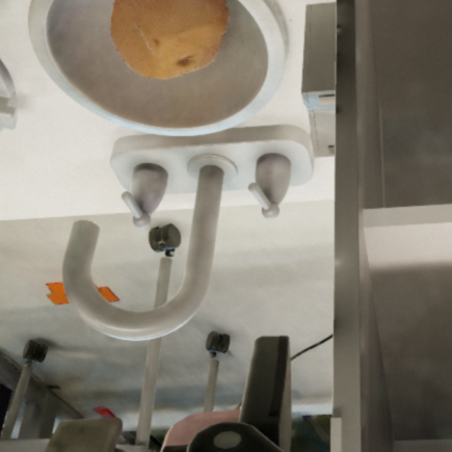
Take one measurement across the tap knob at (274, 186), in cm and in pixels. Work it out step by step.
True size ≈ 2.5 cm
Edge pixels: (255, 180), (287, 191)
Size in the image = √((287 - 255)² + (191 - 180)²) = 34 px
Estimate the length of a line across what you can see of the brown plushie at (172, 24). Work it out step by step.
True size ≈ 7.3 cm
Edge pixels: (112, 11), (224, 37)
Size in the image = √((224 - 112)² + (37 - 11)²) = 115 px
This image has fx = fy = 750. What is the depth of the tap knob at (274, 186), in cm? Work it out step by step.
Depth = focal length × true size / size in the image = 750 × 2.5 / 34 = 55.1 cm
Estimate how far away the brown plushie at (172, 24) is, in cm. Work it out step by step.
Depth = focal length × true size / size in the image = 750 × 7.3 / 115 = 47.6 cm
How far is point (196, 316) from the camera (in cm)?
176.3
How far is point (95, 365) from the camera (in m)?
1.982
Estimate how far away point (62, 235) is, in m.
1.490
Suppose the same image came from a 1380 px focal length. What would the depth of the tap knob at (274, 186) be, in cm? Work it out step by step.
Depth = focal length × true size / size in the image = 1380 × 2.5 / 34 = 101.5 cm
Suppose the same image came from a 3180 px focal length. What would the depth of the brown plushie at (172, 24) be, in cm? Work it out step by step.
Depth = focal length × true size / size in the image = 3180 × 7.3 / 115 = 201.9 cm
